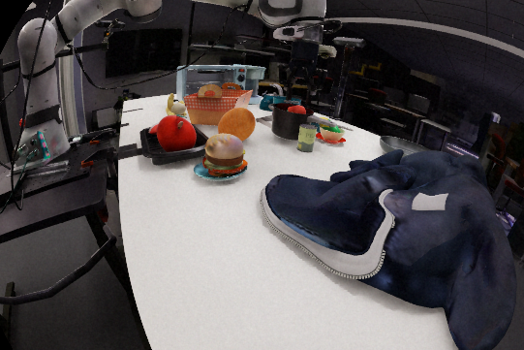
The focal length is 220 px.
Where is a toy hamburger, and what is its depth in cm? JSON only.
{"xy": [228, 151], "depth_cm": 33.2}
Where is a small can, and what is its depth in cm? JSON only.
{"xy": [305, 138], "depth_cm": 50.6}
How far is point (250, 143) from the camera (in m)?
0.532
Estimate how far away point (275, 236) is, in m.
0.259
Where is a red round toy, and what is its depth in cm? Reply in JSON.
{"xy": [183, 136], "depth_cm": 38.2}
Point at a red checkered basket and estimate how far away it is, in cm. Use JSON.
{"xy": [200, 106], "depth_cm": 60.6}
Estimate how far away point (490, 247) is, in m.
0.149
